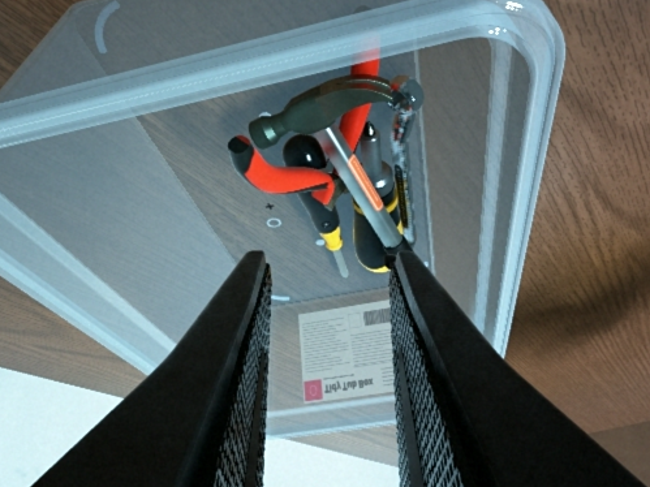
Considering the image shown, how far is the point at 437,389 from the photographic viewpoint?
57 mm

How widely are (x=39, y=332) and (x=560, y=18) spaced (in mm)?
460

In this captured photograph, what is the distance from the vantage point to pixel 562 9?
0.221 metres

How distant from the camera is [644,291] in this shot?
1.467 ft

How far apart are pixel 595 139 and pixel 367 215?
0.481 ft

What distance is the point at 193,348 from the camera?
0.197ft

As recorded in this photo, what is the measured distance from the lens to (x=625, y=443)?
2.759 ft

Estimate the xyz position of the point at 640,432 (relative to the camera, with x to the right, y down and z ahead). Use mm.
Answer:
(541, 325, 835)

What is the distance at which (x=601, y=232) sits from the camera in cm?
36.6

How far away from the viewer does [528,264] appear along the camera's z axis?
39.7 cm

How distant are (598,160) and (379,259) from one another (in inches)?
5.85

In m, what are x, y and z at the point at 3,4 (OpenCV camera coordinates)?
(-0.134, -0.100, 0.202)

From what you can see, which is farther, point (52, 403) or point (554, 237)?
point (52, 403)

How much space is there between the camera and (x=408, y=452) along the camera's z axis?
0.237 feet

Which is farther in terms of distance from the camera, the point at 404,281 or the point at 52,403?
the point at 52,403

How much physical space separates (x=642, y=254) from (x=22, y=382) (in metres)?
0.596

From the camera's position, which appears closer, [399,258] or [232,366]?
[232,366]

